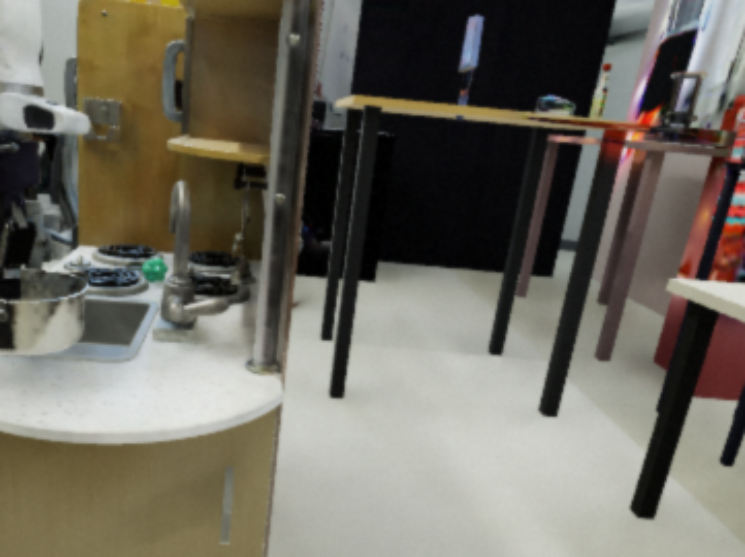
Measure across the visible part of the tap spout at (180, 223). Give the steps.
True size ≈ 12.3 cm
Opposite edges: (180, 182), (180, 277)
Size in pixels = 277 − 182 = 95 px
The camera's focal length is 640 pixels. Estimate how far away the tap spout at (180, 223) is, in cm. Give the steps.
Distance = focal length × true size ÷ size in pixels = 640 × 12.3 ÷ 95 = 82.9 cm
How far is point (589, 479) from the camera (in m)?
1.726
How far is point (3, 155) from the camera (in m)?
0.649
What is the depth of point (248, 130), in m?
0.942
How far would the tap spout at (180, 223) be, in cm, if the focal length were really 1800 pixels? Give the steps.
Distance = focal length × true size ÷ size in pixels = 1800 × 12.3 ÷ 95 = 233.1 cm
